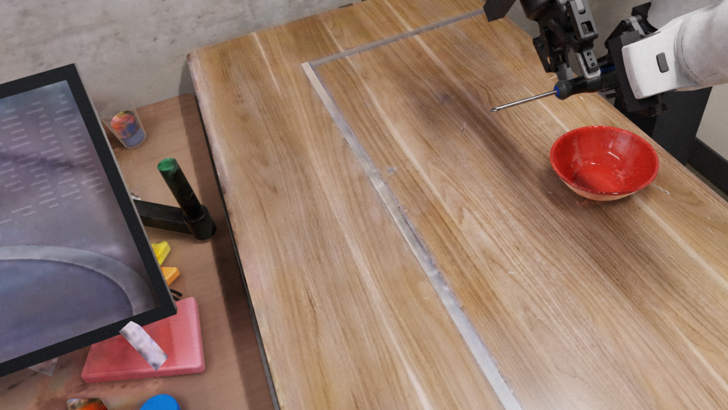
How distant is the clear cup seen at 135,132 from the red bowl seen at 576,153? It comes to 0.984 m.
Is the red bowl seen at 576,153 farther from the camera than the screwdriver seen at 566,86, or is it the other way around? The farther one is the red bowl.
For this image, determine the depth of the clear cup seen at 135,132. The camera is 1.395 m from the clear cup seen at 135,132.
what's the gap in depth from the point at 103,137 to the point at 519,63 0.464 m, approximately.
What depth would a depth sensor at the camera report for the point at 525,104? Estimated at 1.153 m.
Report the point-to-point distance between the point at 519,63 and the screwdriver seen at 566,86. I'd say 0.438 m.
How far do you reckon the point at 525,104 is from the point at 103,137? Close to 0.761 m.
